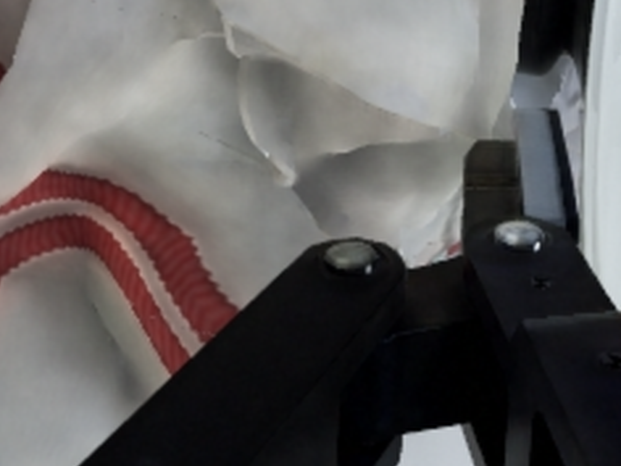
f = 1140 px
Compute the depth of the point at column 411, row 306 in camera coordinates.
Around 4.8 inches
Could you check if the point at column 14, row 96 is closer to the camera than 10 inches?
Yes
What's the distance to the point at column 9, row 383 from the camera position?
Around 7.3 inches
The point at column 401, row 88 nearer to the lens than the point at column 430, row 290?
No
Depth estimate for the point at column 424, row 25, please.
Around 6.1 inches
how far away is the point at column 193, row 46 from the camera in this shot
Around 6.8 inches
